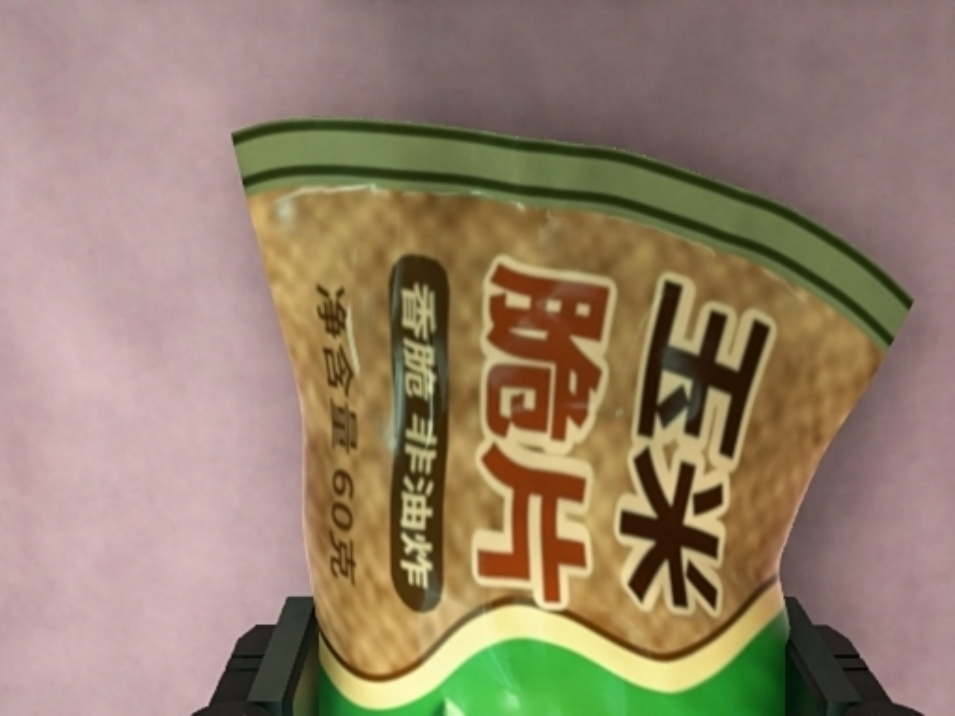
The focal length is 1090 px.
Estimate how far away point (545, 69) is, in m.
0.19
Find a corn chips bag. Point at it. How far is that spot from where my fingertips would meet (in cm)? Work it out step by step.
Where the fingertips would meet: at (538, 639), depth ≈ 19.6 cm
Corn chips bag: at (631, 476), depth ≈ 15.6 cm
Ahead = object depth - fingertip depth = 15.6 - 19.6 = -4.0 cm
Right of the fingertips ≈ 1.1 cm
Down from the fingertips ≈ -3.4 cm
Distance = √(ahead² + right² + down²) = √((-4.0)² + 1.1² + (-3.4)²) = 5.4 cm
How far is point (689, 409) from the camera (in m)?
0.16
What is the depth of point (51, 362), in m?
0.22
